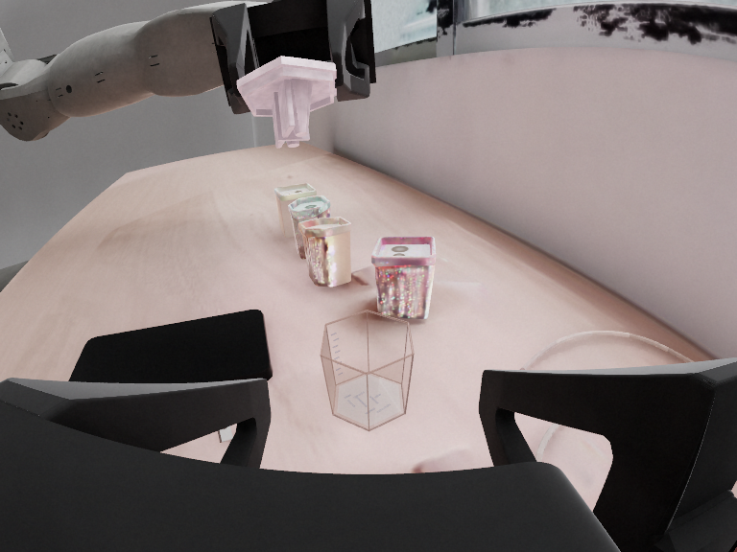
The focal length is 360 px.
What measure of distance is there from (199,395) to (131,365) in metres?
0.184

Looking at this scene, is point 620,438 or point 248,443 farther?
point 248,443

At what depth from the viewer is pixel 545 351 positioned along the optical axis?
205mm

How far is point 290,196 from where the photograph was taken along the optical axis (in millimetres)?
361

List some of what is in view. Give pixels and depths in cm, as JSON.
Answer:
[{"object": "pink glittery container", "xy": [394, 290], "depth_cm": 23.8}]

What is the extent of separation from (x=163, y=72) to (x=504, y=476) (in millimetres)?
387

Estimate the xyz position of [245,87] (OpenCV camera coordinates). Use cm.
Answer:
(-4.8, -7.3, 12.0)

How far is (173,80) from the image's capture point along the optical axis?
27.4 centimetres

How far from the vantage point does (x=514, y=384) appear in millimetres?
76

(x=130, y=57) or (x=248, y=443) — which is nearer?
(x=248, y=443)

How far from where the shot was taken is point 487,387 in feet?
0.308

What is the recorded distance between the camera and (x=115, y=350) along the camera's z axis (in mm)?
204

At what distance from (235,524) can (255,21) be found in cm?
22.2

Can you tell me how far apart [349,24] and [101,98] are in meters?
0.327

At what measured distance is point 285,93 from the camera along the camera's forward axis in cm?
12.0

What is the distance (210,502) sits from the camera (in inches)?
0.80

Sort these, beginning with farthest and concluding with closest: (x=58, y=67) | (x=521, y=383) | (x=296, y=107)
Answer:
(x=58, y=67)
(x=296, y=107)
(x=521, y=383)

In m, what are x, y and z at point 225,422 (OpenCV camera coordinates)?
(-0.031, 0.032, 0.069)
